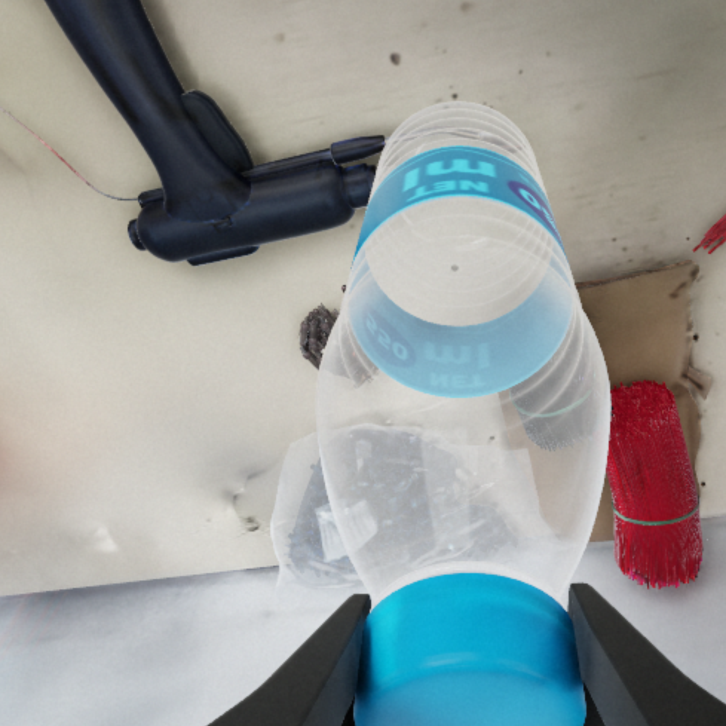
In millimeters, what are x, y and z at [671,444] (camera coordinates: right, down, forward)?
(168, 45, 355)

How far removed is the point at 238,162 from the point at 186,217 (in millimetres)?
37

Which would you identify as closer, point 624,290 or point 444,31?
point 444,31

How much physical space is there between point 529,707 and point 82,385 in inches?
16.11

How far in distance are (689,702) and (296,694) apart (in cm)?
4.1

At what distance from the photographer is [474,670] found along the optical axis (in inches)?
3.30

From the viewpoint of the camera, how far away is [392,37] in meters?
0.314

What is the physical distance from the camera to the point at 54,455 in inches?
19.13

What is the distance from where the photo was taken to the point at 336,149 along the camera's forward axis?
32.8cm

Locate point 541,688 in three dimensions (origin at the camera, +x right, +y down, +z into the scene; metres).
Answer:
(0.023, 0.042, 0.085)

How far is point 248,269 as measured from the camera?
15.30 inches

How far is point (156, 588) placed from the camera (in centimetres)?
57.1

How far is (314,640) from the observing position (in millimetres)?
91

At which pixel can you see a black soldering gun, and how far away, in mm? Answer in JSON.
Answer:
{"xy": [193, 161], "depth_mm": 334}

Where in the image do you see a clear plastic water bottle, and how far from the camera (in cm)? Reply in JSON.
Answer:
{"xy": [469, 414], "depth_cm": 11.2}

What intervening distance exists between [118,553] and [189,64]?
357mm

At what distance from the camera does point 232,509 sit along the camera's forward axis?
0.496 meters
